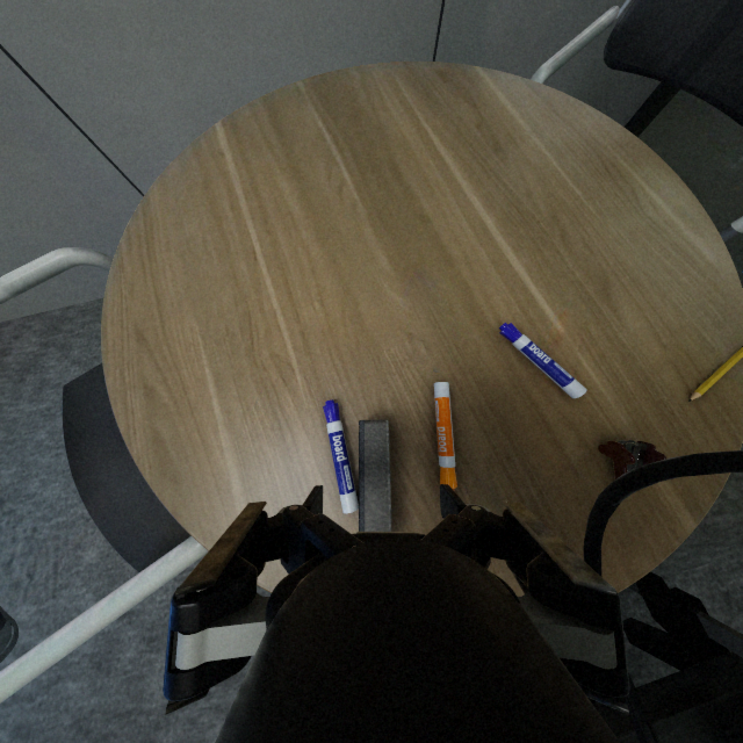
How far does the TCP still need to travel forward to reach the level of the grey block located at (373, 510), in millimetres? 31mm
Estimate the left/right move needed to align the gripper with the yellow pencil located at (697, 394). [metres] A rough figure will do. 0.39m to the right
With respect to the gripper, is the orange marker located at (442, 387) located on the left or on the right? right
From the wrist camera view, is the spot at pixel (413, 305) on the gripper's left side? nope
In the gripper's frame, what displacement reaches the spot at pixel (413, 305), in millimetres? 51mm to the right, 200mm up and 116mm forward
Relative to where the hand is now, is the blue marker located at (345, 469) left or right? left
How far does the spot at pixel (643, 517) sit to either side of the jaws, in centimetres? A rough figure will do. 29cm to the right
